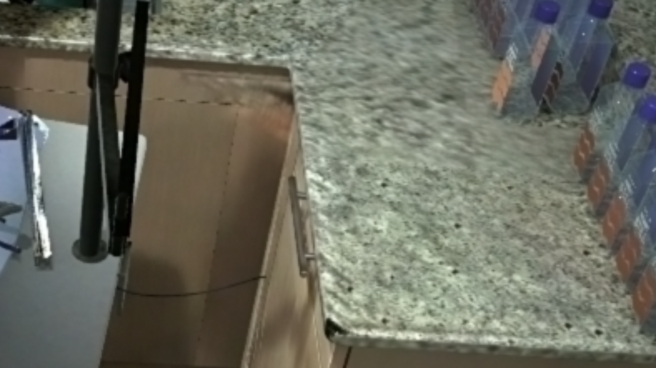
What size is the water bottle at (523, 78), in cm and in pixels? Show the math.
True size ≈ 15.3 cm
Endpoints: (510, 118), (543, 23)
Size in the image = √((543 − 510)² + (118 − 23)²) = 101 px
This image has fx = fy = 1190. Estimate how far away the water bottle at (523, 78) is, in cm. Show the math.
Depth = focal length × true size / size in the image = 1190 × 15.3 / 101 = 180.3 cm
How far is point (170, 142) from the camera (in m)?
1.969
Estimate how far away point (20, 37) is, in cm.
180.8
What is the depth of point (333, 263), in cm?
150.7
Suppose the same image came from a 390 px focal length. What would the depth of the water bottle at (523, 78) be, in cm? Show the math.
Depth = focal length × true size / size in the image = 390 × 15.3 / 101 = 59.1 cm
